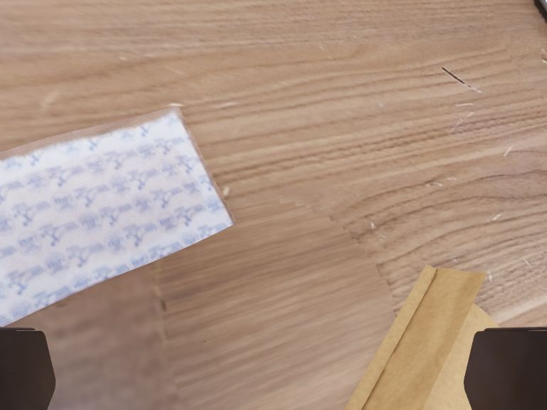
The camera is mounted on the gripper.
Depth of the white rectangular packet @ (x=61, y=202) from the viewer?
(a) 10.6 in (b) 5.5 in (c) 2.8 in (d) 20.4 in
a
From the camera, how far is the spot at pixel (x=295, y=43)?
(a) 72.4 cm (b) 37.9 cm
b
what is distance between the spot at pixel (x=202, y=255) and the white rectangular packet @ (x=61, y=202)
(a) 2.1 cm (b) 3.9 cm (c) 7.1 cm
c
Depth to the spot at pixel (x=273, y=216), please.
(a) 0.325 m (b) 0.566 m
a
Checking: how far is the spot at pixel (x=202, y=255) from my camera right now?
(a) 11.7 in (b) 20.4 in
a
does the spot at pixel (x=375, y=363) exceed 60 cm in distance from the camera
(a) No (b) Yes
a
